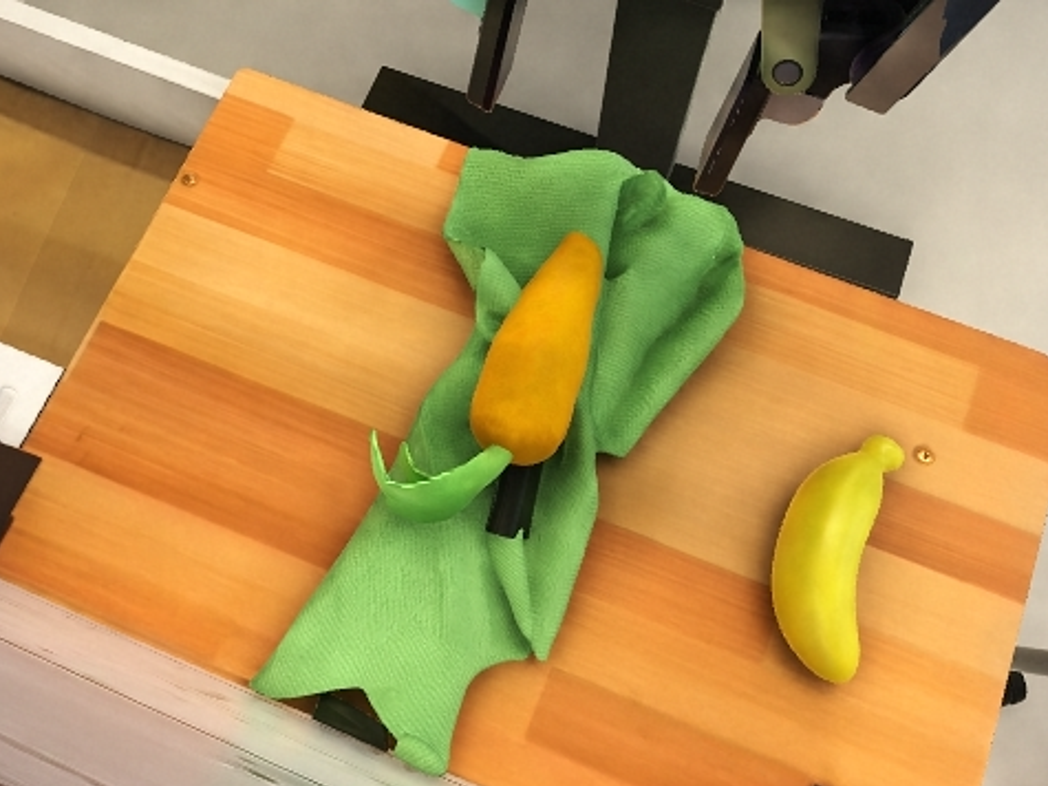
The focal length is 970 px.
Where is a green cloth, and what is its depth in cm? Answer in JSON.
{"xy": [678, 294], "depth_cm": 40.5}
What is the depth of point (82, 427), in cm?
39.9
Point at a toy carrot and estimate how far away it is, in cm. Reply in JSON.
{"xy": [543, 378], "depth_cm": 34.8}
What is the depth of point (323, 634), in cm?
35.1
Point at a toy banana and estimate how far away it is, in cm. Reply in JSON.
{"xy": [839, 502], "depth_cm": 35.8}
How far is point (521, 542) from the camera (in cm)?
36.6
